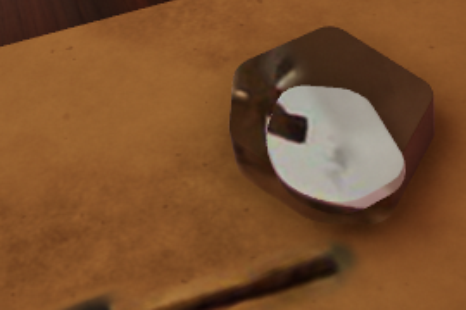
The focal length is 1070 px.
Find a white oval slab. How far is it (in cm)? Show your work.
Pixel: (313, 166)
Endpoints: (276, 173), (381, 121)
Size in pixels = √((381 − 276)² + (173 − 121)²) = 117 px
True size ≈ 3.7 cm
Depth = focal length × true size / size in pixels = 1070 × 3.7 / 117 = 33.8 cm
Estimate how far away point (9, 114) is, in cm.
40.5
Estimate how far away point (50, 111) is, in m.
0.401
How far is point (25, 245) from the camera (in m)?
0.354
